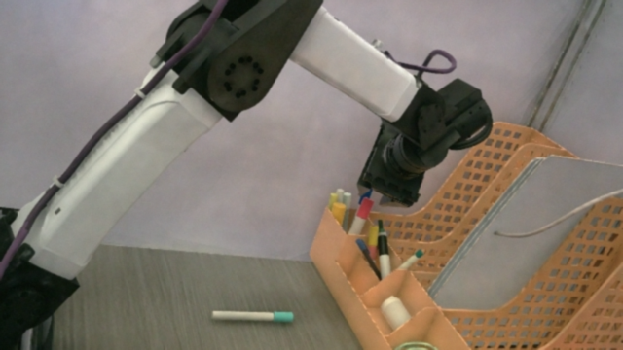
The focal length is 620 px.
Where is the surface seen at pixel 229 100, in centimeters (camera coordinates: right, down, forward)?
(-6.9, -6.2, 51.8)

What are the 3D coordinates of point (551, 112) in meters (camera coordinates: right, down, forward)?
(0.394, -0.103, 1.016)

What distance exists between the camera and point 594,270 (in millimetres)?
847

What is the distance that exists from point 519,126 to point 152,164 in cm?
67.0

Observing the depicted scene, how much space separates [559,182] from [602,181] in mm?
81

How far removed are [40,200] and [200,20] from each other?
20.2 centimetres

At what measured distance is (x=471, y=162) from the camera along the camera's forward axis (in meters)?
1.007

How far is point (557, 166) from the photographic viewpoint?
68.2 cm

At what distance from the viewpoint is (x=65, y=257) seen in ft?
1.703

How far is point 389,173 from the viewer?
0.822m

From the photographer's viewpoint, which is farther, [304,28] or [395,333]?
[395,333]

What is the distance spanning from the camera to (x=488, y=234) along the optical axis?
0.737m

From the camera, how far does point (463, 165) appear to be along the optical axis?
39.42 inches

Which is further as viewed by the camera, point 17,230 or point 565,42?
point 565,42

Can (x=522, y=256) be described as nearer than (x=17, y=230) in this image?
No

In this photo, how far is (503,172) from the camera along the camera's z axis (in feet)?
3.037

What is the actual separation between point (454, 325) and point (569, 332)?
13.9 cm
